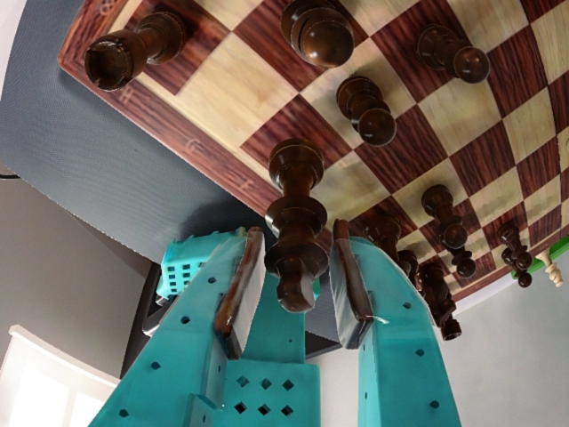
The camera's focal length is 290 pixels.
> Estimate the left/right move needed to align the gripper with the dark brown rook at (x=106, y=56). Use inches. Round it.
left 2
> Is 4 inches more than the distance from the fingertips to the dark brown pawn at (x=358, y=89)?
Yes
